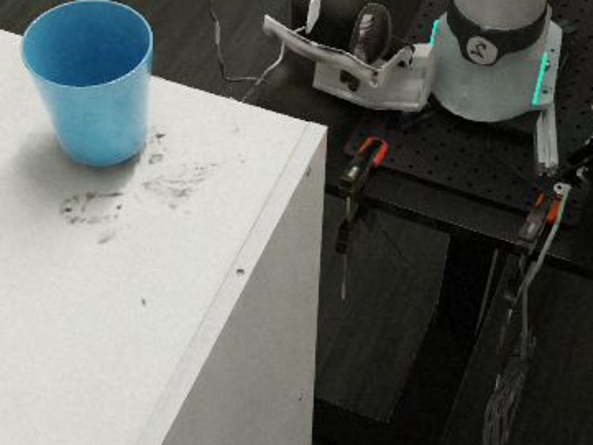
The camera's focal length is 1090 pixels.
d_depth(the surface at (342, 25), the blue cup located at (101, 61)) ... 0.60 metres
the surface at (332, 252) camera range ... 2.40 metres
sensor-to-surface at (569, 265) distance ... 1.29 metres
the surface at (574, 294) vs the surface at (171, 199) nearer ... The surface at (171, 199)
